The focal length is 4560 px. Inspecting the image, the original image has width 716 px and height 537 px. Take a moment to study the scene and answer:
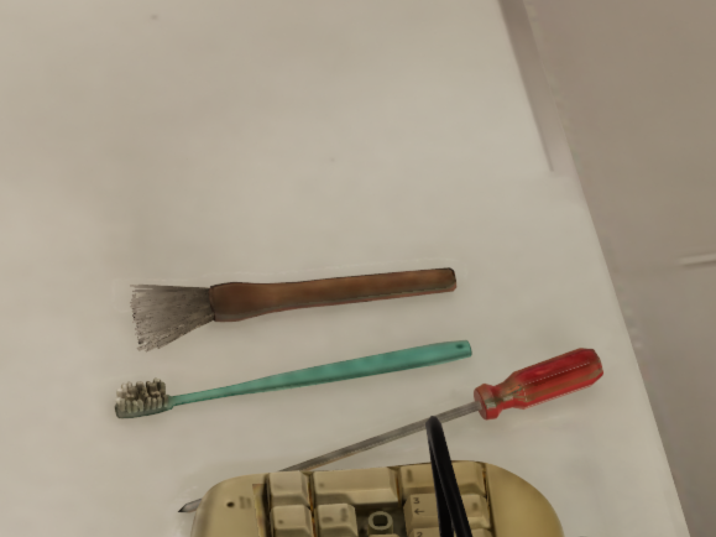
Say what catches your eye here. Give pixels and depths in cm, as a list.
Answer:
- red handled screwdriver [531, 384]: 203.3 cm
- brown handled brush [198, 305]: 207.9 cm
- green toothbrush [130, 399]: 203.5 cm

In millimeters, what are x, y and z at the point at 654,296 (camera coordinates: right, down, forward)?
(183, 17, 2809)

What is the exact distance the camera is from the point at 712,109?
2.923 meters

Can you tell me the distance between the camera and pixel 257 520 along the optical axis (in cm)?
197.9

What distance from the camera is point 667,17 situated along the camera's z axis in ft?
9.784

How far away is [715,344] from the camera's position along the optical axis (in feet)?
9.123

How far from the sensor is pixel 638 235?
284.5cm

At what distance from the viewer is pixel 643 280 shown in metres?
2.819

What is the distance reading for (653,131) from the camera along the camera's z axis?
2.909m

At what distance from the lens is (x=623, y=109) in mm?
2923
